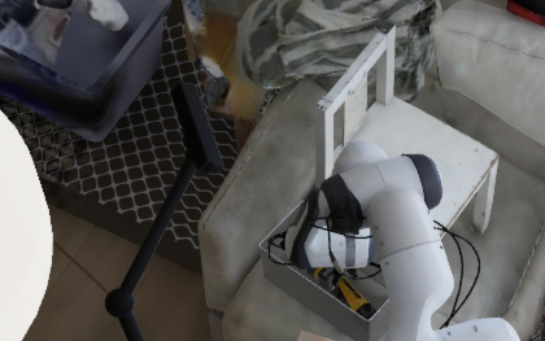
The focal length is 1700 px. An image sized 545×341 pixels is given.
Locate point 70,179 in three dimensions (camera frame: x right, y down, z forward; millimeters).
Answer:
(-518, 23, 4374)

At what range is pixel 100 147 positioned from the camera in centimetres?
442.1

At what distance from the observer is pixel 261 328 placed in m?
3.69

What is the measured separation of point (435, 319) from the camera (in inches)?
144.65

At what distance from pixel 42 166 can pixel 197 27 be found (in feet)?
2.31

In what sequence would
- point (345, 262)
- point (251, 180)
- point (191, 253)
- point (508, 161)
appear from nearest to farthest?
1. point (345, 262)
2. point (251, 180)
3. point (508, 161)
4. point (191, 253)

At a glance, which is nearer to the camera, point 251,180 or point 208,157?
point 208,157

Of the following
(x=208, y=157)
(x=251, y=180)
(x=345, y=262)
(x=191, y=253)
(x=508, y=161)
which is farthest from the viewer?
(x=191, y=253)

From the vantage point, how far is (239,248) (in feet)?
12.18

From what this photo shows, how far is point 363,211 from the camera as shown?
2897mm

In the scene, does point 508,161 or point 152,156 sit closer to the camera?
point 508,161

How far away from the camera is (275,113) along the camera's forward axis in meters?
3.74

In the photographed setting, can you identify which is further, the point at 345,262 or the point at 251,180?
the point at 251,180

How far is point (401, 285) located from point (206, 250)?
0.94 meters

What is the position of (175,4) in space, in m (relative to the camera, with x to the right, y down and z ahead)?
(-0.264, -0.453, 4.648)

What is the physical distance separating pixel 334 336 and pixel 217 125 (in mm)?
970

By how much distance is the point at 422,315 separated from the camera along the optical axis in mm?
2789

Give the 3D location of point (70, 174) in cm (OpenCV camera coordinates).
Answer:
(-51.9, 1.0, 438.2)

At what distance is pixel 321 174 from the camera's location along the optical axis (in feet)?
11.65

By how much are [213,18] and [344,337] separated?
32.51 inches

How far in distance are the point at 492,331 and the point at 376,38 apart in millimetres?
862

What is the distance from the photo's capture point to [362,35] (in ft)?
12.19

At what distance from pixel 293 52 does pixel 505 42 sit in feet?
1.50
